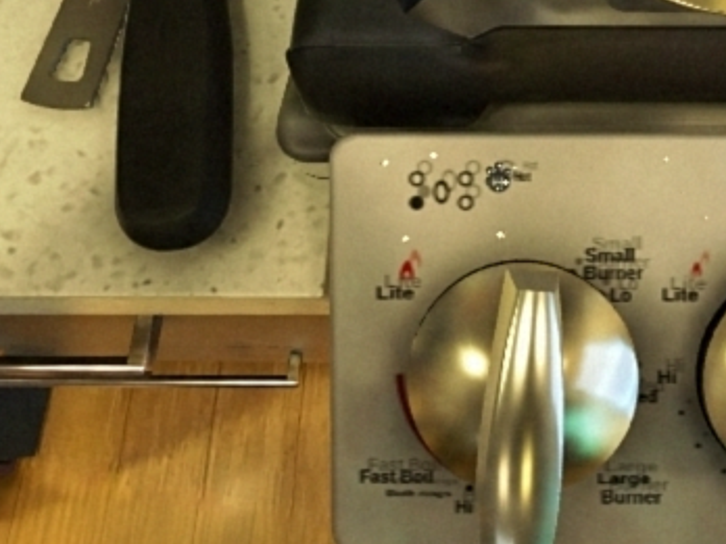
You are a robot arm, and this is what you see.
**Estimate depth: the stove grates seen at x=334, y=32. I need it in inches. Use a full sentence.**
Relative to the camera, the stove grates seen at x=334, y=32 sit at a depth of 6 inches.

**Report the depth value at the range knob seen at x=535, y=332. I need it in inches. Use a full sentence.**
Looking through the camera, the range knob seen at x=535, y=332 is about 5 inches away.

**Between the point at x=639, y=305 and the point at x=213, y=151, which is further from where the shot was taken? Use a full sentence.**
Of the point at x=213, y=151 and the point at x=639, y=305, the one sitting further away is the point at x=213, y=151.

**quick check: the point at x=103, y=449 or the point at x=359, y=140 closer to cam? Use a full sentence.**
Of the point at x=103, y=449 and the point at x=359, y=140, the lower depth value goes to the point at x=359, y=140.

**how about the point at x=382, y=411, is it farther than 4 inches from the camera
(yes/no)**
yes

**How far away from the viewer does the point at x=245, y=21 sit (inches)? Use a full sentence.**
The camera is separated from the point at x=245, y=21 by 8 inches.

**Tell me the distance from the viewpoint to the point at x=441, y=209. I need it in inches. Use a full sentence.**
In this image, the depth of the point at x=441, y=209 is roughly 6 inches.

